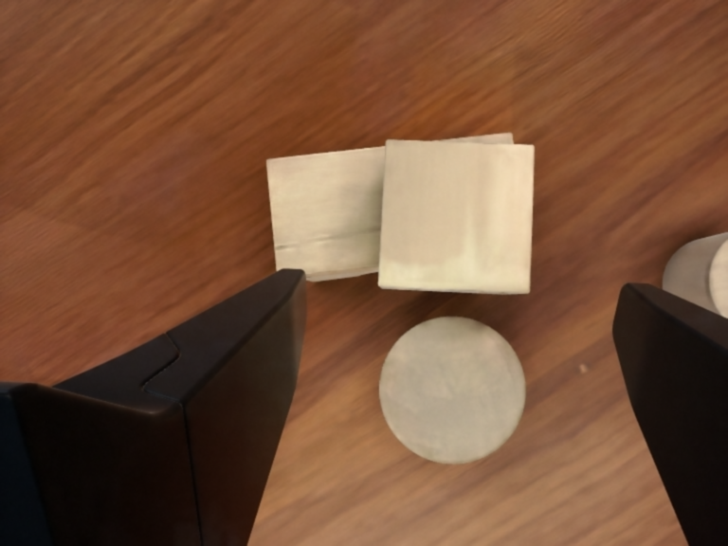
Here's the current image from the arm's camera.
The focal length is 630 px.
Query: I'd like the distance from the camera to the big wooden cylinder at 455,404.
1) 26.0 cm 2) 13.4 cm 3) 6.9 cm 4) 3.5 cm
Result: 2
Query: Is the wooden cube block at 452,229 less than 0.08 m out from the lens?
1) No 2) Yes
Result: 1
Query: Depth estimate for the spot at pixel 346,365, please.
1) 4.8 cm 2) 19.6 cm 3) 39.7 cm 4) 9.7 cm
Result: 2
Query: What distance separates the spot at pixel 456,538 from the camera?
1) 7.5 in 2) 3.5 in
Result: 1
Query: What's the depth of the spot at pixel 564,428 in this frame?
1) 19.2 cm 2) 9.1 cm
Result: 1
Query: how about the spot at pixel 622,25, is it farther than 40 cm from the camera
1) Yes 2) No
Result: 2
